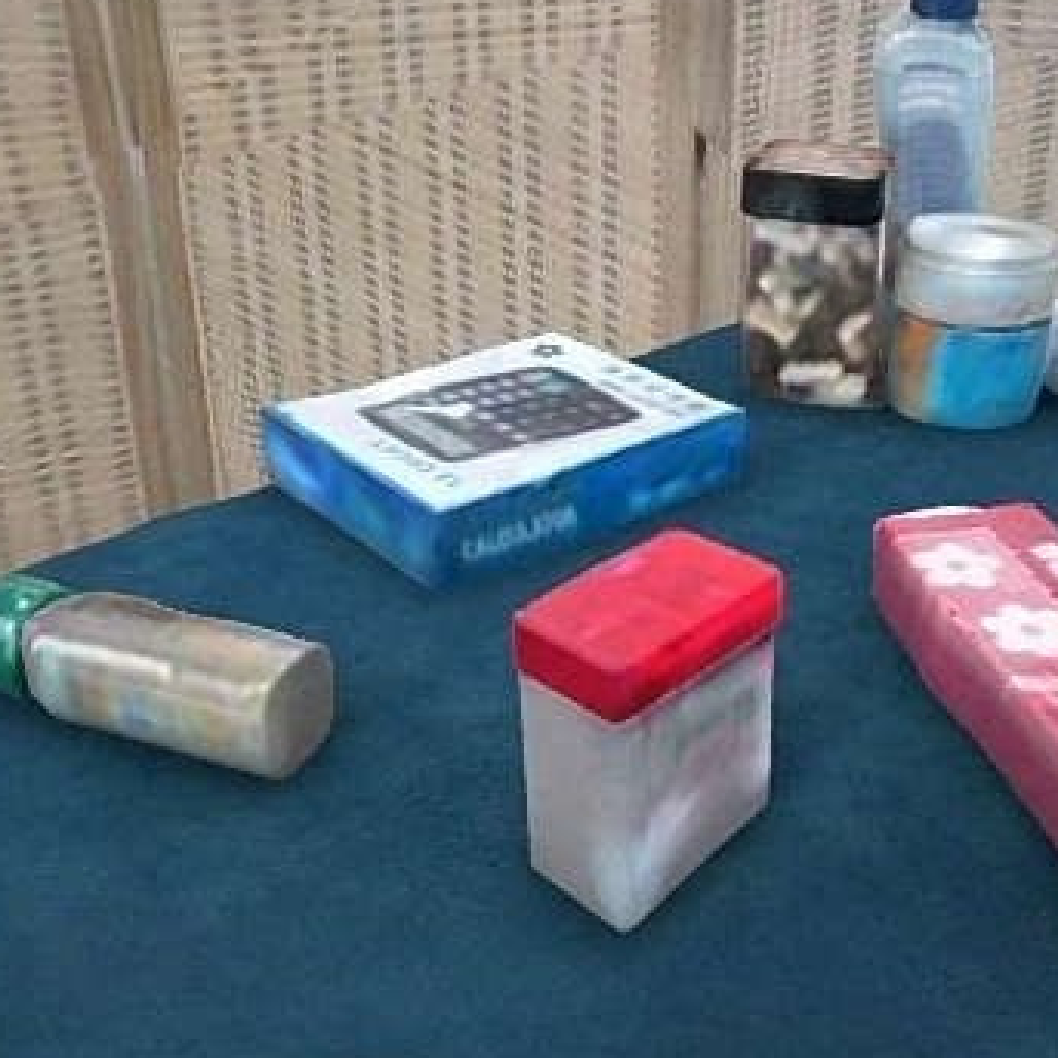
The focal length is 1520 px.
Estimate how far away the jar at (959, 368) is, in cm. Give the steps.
Actual span ~ 6.6 cm
Edges: (888, 364), (1042, 374)
Apparent span = sqrt((1042 - 888)**2 + (374 - 364)**2) = 154 px
Depth = focal length * actual span / apparent span = 1520 * 6.6 / 154 = 65.1 cm
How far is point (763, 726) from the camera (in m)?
0.408
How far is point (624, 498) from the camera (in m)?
0.576
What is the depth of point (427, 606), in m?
0.525
